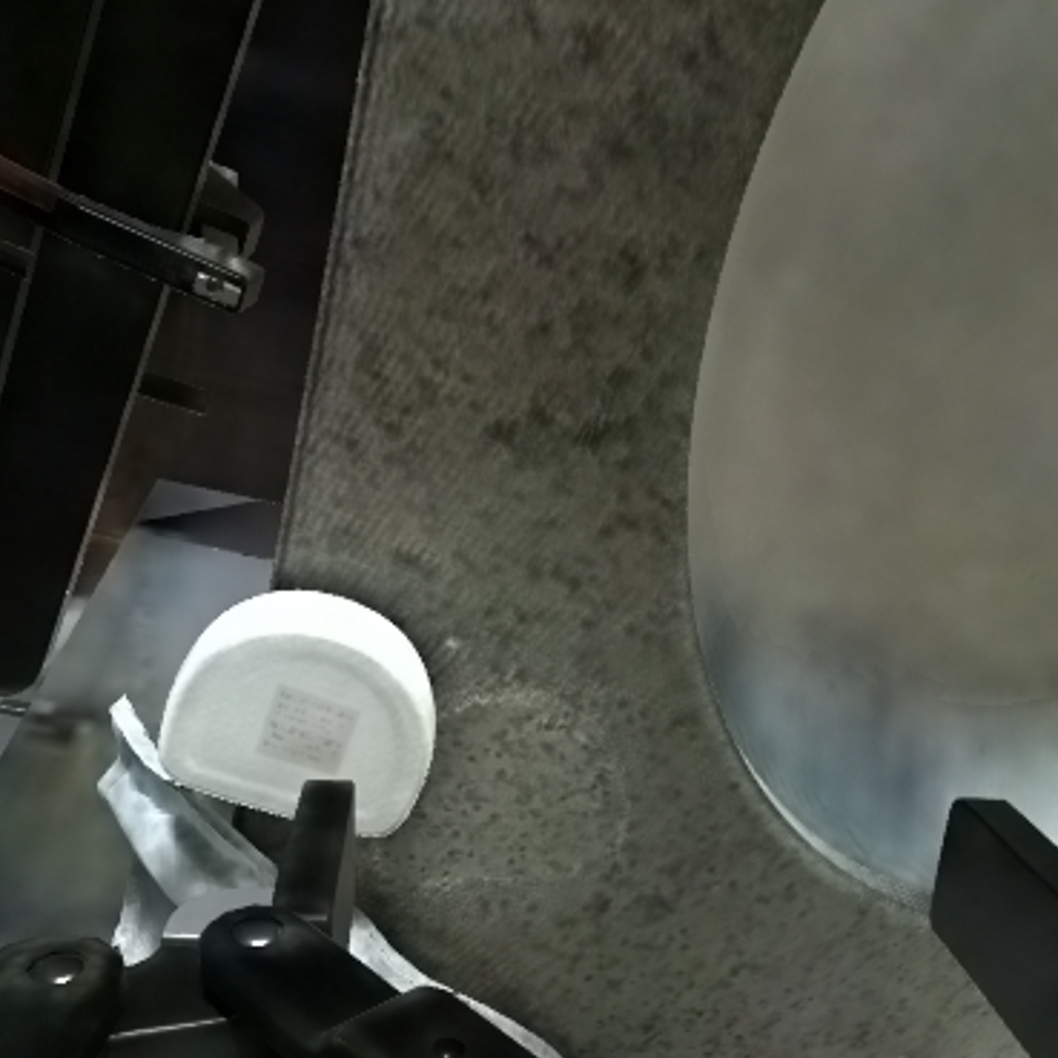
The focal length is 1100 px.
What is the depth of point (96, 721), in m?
0.80
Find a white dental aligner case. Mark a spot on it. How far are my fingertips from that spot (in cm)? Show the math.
Where the fingertips would meet: pixel (629, 809), depth ≈ 17.1 cm
White dental aligner case: pixel (359, 680), depth ≈ 30.6 cm
Forward = object depth - fingertip depth = 30.6 - 17.1 = 13.5 cm
Right of the fingertips ≈ -5.0 cm
Down from the fingertips ≈ -2.0 cm
Distance = √(forward² + right² + down²) = √(13.5² + (-5.0)² + (-2.0)²) = 14.5 cm
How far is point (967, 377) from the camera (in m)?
0.44
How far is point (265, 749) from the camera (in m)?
0.32
